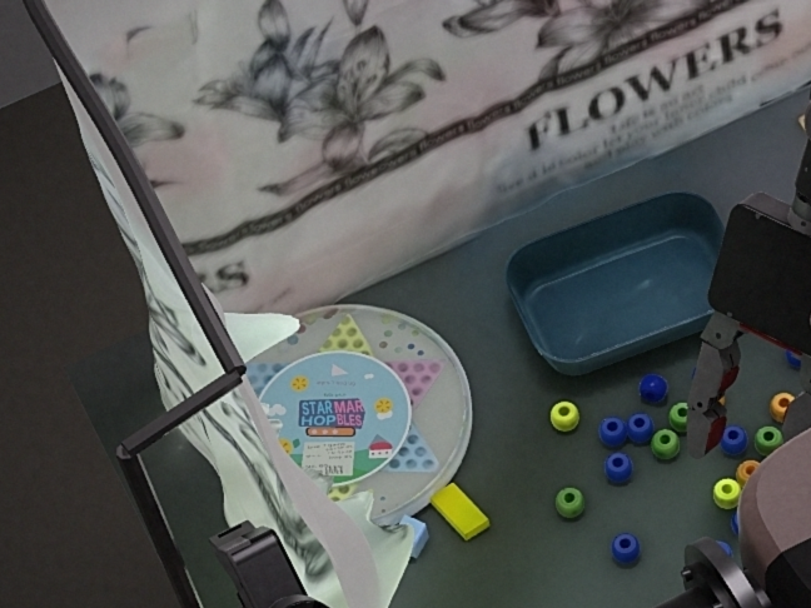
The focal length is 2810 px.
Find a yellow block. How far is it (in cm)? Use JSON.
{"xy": [469, 513], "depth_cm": 280.0}
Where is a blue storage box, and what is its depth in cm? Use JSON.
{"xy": [640, 288], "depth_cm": 293.7}
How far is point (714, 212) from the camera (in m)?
2.917
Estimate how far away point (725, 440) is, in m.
2.817
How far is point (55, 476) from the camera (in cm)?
374.1
